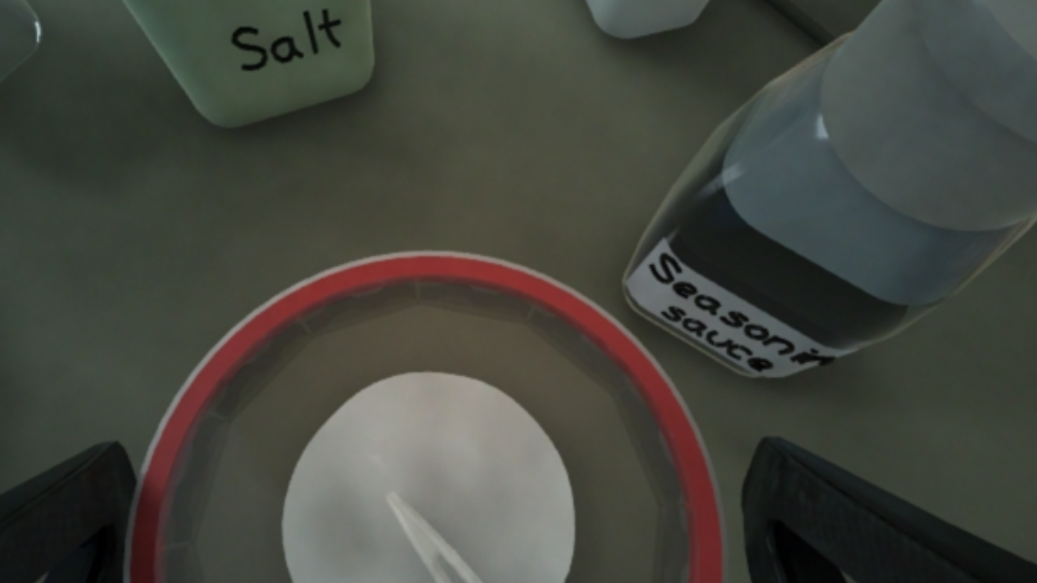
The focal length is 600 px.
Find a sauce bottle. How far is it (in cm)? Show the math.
Location: (766, 302)
Endpoints: (710, 137), (907, 326)
Span in the image = sqrt((907 - 710)**2 + (326 - 137)**2) = 273 px
Physical span ~ 5.8 cm
Distance from the camera = focal length * physical span / span in the image = 600 * 5.8 / 273 = 12.7 cm
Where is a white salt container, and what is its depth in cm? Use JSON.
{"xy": [240, 17], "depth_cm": 16.0}
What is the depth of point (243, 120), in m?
0.199
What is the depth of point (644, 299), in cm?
17.3
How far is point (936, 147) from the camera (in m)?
0.088
